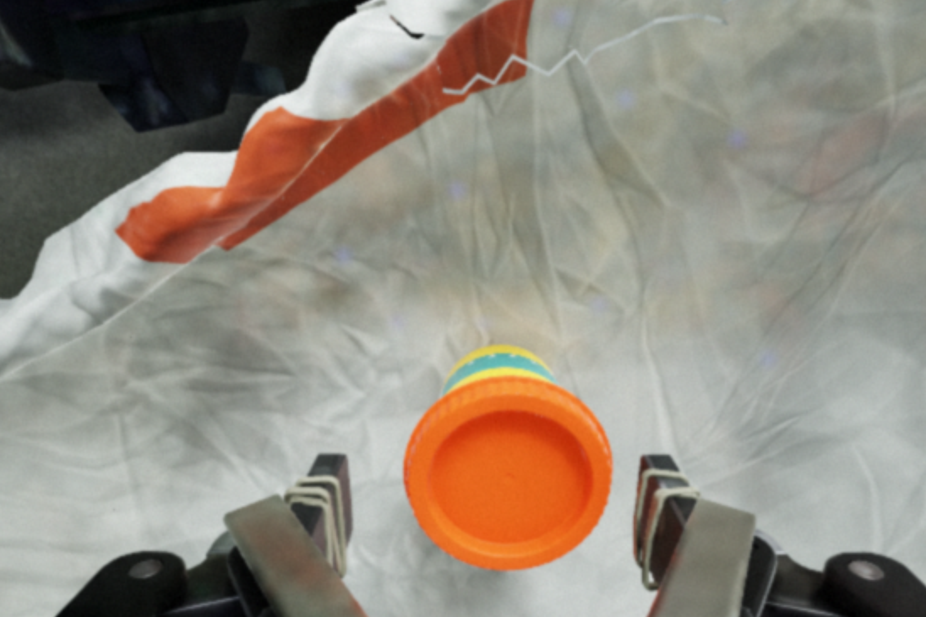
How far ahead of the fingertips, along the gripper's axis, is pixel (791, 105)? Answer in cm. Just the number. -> 3.9
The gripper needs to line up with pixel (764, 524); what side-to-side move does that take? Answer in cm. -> right by 9.5
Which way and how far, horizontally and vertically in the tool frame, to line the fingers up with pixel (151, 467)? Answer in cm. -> left by 10.6; down by 1.6
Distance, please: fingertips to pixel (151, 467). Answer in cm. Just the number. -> 11.3
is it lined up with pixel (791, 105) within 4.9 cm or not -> no
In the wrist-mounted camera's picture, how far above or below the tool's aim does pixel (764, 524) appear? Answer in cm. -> down by 4.2
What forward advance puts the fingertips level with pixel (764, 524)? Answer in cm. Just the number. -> 4.3
